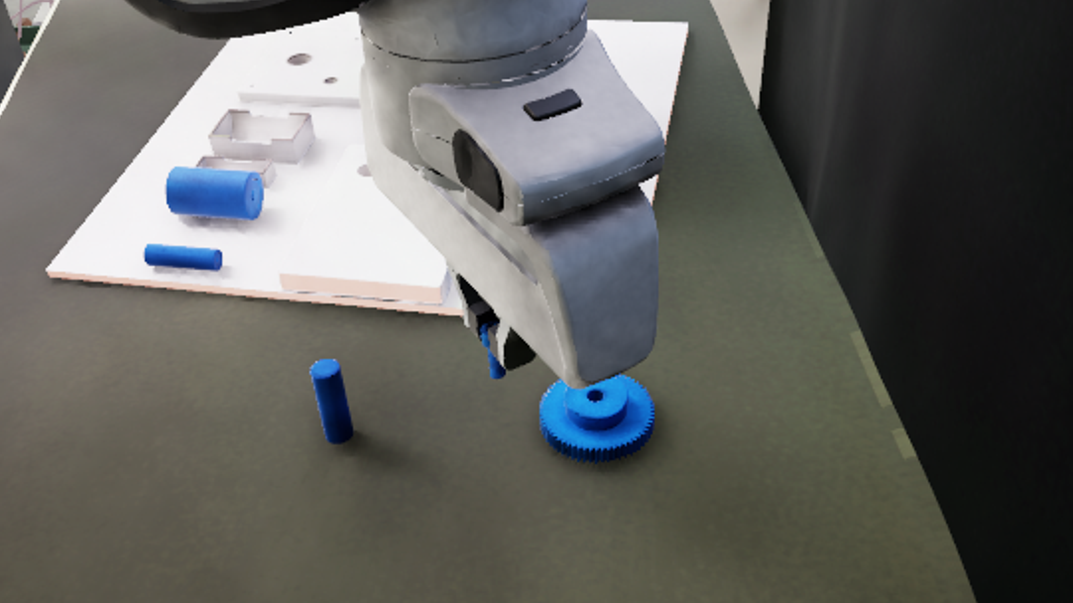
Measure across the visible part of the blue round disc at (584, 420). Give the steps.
True size ≈ 6.1 cm
Edge pixels: (539, 424), (654, 416)
Size in pixels = √((654 - 539)² + (424 - 416)²) = 115 px
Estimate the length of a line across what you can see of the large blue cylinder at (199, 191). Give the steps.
True size ≈ 6.5 cm
Edge pixels: (164, 189), (263, 196)
Size in pixels = √((263 - 164)² + (196 - 189)²) = 99 px
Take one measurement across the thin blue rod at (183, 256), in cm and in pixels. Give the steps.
True size ≈ 5.2 cm
Edge pixels: (143, 253), (222, 260)
Size in pixels = √((222 - 143)² + (260 - 253)²) = 79 px
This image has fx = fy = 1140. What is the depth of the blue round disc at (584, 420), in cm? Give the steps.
Depth = focal length × true size / size in pixels = 1140 × 6.1 / 115 = 60.5 cm
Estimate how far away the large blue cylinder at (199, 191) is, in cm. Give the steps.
Depth = focal length × true size / size in pixels = 1140 × 6.5 / 99 = 74.8 cm
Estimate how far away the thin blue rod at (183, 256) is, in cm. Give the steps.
Depth = focal length × true size / size in pixels = 1140 × 5.2 / 79 = 75.0 cm
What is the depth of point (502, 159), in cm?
39.5
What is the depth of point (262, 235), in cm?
76.3
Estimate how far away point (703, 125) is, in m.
0.830
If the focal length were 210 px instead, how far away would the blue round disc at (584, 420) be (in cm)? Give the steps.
Depth = focal length × true size / size in pixels = 210 × 6.1 / 115 = 11.1 cm
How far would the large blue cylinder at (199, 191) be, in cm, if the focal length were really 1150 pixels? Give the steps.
Depth = focal length × true size / size in pixels = 1150 × 6.5 / 99 = 75.5 cm
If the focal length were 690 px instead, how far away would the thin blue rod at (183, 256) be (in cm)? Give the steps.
Depth = focal length × true size / size in pixels = 690 × 5.2 / 79 = 45.4 cm
